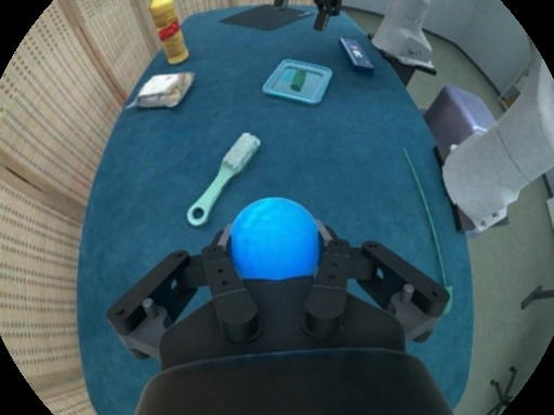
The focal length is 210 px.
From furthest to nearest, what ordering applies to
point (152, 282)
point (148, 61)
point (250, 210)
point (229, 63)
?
point (148, 61) > point (229, 63) > point (250, 210) > point (152, 282)

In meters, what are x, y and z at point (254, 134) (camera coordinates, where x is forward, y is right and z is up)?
(0.330, -0.036, 0.120)

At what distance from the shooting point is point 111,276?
0.801 feet

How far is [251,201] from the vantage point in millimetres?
288

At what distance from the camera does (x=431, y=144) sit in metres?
0.335

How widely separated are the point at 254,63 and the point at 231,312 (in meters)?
0.515

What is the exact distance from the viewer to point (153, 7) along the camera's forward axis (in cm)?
25.5

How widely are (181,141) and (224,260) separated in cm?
31.2

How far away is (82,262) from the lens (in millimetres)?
248

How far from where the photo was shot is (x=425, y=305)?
0.061m

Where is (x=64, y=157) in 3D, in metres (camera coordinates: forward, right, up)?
(0.357, -0.590, 0.140)

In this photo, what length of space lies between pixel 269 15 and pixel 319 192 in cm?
73.7

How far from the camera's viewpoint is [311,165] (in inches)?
12.16

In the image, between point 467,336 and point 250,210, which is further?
point 467,336

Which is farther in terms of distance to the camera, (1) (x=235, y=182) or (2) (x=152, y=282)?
(1) (x=235, y=182)

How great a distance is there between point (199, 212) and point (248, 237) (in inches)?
7.52

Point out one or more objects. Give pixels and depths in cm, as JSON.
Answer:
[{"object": "clear blue plastic tray", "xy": [280, 85], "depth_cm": 37.5}, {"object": "clear plastic bag", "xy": [154, 94], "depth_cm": 33.4}, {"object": "yellow bottle", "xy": [169, 38], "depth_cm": 34.9}, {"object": "light green brush", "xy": [232, 158], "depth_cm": 28.8}]

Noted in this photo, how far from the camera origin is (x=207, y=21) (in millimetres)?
552
